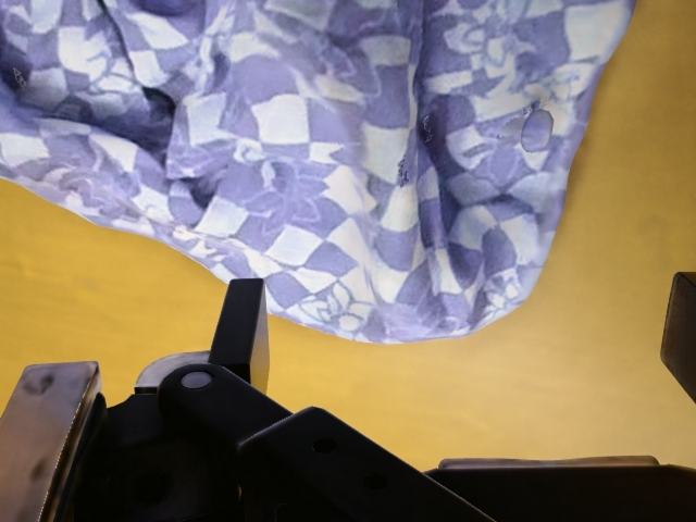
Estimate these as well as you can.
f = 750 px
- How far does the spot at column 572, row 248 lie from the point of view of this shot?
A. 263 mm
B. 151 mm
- A
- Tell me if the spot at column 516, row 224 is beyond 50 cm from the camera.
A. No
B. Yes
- A
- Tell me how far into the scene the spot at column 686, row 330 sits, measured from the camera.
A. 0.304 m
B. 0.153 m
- B
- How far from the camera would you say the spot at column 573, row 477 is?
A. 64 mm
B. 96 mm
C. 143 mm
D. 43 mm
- B
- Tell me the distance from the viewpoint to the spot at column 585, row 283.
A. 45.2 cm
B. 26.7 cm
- B
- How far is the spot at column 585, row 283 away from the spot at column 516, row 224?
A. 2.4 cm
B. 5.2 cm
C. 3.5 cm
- B
